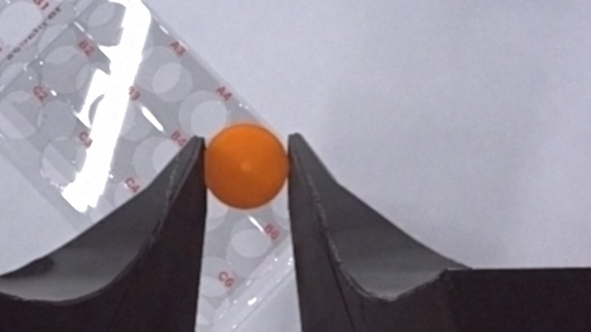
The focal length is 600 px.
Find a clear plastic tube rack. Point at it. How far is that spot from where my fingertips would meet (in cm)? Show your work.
Where the fingertips would meet: pixel (244, 129), depth ≈ 14.4 cm
Clear plastic tube rack: pixel (105, 88), depth ≈ 22.1 cm
Forward = object depth - fingertip depth = 22.1 - 14.4 = 7.7 cm
Right of the fingertips ≈ -5.3 cm
Down from the fingertips ≈ -1.3 cm
Straight-line distance = sqrt(forward^2 + right^2 + down^2) = sqrt(7.7^2 + (-5.3)^2 + (-1.3)^2) = 9.4 cm
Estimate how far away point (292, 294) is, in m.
0.289
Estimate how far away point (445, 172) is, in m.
0.294
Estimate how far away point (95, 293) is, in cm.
6.3
